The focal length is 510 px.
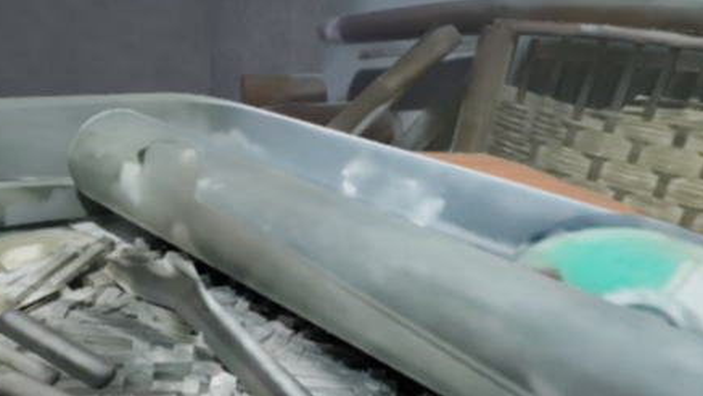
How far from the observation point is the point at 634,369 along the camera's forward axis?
10.0cm

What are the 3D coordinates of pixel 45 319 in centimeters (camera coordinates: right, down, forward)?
(-8.5, 3.4, 14.8)

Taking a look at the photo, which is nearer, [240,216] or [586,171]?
[240,216]

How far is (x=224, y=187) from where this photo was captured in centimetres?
16.2

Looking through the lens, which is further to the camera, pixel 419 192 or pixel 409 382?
pixel 419 192

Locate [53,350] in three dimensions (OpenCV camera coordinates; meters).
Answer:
(-0.071, 0.037, 0.126)

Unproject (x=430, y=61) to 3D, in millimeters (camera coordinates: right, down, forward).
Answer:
(135, -230, 857)

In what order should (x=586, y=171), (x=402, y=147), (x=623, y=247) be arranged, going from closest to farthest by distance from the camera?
(x=623, y=247) < (x=586, y=171) < (x=402, y=147)

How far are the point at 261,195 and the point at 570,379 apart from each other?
3.88 inches

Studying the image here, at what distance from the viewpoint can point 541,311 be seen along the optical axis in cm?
11.2

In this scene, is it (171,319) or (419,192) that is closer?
(171,319)

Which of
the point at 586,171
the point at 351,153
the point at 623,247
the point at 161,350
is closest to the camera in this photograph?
the point at 161,350

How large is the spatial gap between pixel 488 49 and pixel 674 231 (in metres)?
0.854

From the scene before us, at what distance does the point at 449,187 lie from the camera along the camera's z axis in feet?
0.814

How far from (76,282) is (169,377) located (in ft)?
0.203

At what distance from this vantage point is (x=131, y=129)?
0.637ft

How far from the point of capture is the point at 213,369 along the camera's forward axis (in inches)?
5.55

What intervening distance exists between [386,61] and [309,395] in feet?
4.863

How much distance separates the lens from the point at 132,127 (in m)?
0.195

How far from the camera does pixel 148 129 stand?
193mm

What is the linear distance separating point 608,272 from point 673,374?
6.8 cm

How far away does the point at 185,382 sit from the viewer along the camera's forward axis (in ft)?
0.438
